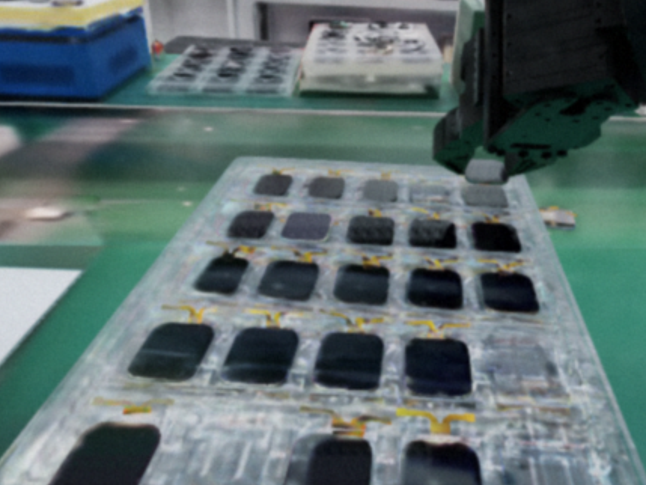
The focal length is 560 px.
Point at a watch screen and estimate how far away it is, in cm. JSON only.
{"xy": [485, 172], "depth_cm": 47.8}
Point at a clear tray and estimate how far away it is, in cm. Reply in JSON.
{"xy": [559, 402], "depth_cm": 29.0}
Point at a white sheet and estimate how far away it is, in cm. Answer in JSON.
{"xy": [21, 297], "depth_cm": 43.7}
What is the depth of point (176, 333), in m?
0.32
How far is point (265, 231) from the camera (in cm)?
43.1
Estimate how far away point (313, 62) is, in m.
0.93
